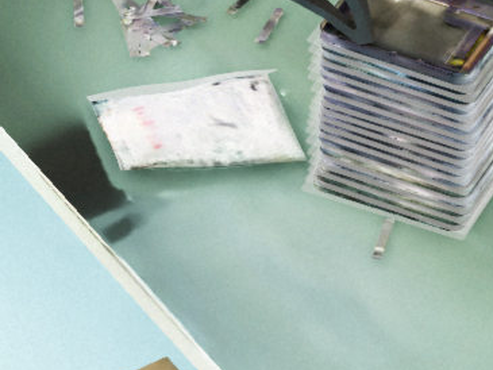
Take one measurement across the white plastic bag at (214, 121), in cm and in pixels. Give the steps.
Real size ≈ 13.4 cm
Edge pixels: (105, 132), (286, 114)
Size in pixels = √((286 - 105)² + (132 - 114)²) = 182 px
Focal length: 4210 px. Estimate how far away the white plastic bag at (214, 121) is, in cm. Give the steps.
Distance = focal length · real size / size in pixels = 4210 · 13.4 / 182 = 310.0 cm
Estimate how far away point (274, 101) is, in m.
3.141
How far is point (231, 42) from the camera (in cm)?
321.4
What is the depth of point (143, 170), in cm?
309.5
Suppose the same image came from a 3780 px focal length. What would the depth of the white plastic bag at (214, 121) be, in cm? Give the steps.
Distance = focal length · real size / size in pixels = 3780 · 13.4 / 182 = 278.3 cm
